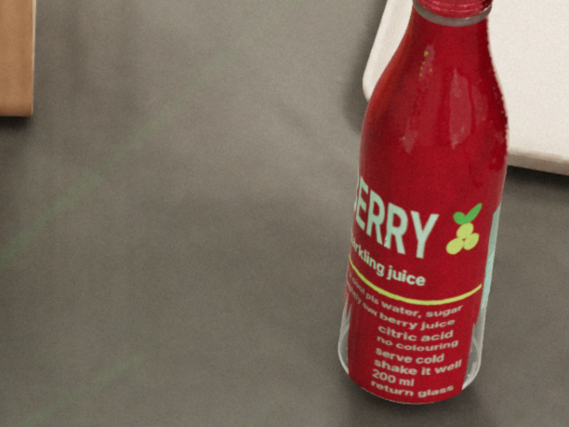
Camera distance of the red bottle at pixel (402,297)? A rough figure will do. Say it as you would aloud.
One hundred three centimetres
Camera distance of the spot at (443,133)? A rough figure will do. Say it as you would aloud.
Ninety-nine centimetres
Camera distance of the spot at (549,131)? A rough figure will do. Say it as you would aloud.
One hundred twenty centimetres
